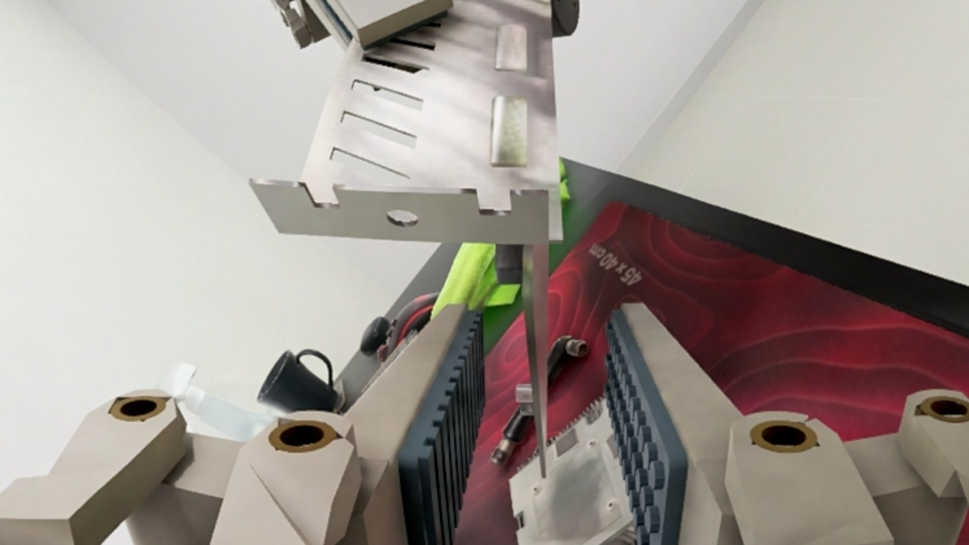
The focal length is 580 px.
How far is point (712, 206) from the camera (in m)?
0.403
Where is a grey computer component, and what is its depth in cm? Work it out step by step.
Position in the image: (513, 160)
Endpoints: (254, 194), (560, 179)
Size in the image = sqrt((560 - 254)**2 + (194 - 179)**2) = 306 px
Actual size ~ 4.6 cm
Distance from the camera = focal length * actual size / size in the image = 580 * 4.6 / 306 = 8.7 cm
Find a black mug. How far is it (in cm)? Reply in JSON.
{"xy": [288, 393], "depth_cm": 72.7}
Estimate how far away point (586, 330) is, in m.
0.421
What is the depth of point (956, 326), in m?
0.198
